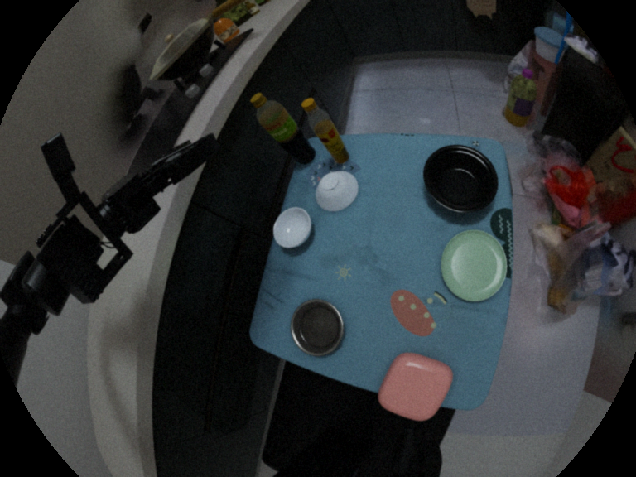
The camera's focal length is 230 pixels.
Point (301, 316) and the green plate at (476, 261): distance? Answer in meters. I get 0.384 metres.
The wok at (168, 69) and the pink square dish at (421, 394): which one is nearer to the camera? The pink square dish is nearer.
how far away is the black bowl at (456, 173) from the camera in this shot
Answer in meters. The depth is 0.436 metres.
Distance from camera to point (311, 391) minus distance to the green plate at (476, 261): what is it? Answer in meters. Point (311, 391) is 0.248 metres farther back.
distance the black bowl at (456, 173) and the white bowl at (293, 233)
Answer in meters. It's about 0.408 metres.
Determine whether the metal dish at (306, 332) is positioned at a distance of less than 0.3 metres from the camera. no
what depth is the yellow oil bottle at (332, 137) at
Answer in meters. 0.478 metres, roughly.
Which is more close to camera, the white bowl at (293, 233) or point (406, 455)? It's point (406, 455).
